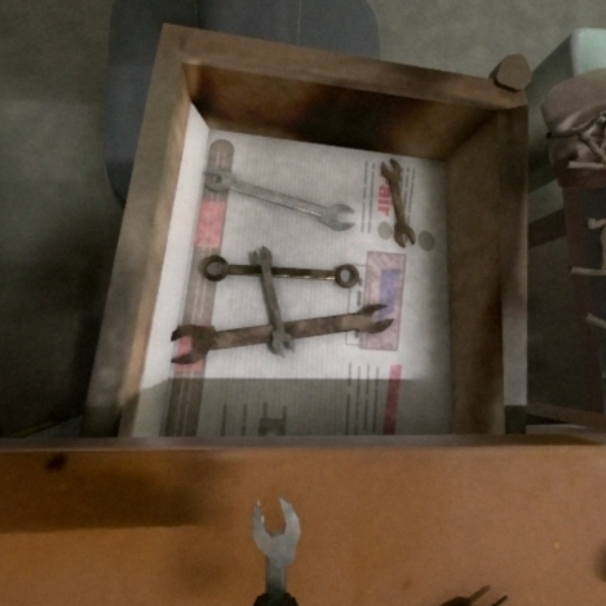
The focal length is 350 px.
How much left-right adjustment before the fingers are lined up with the wooden tool drawer at (261,89)? (Unit: cm) Positive means right.
Answer: -1.1
How much left-right adjustment before the fingers are lined up with the brown spanner at (394,190)? (Unit: cm) Count right as positive.
Answer: 10.5
How much left-right adjustment before the fingers are lined up with the large brown spanner at (212,340)? (Unit: cm) Positive means right.
Answer: -5.1
How much left-right adjustment before the fingers are lined up with the thin ring spanner at (330,275)? (Unit: cm) Positive means right.
Answer: 4.5
How much left-right adjustment before the fingers are lined up with the bright medium spanner at (326,220)? (Unit: cm) Positive means right.
Answer: 4.3
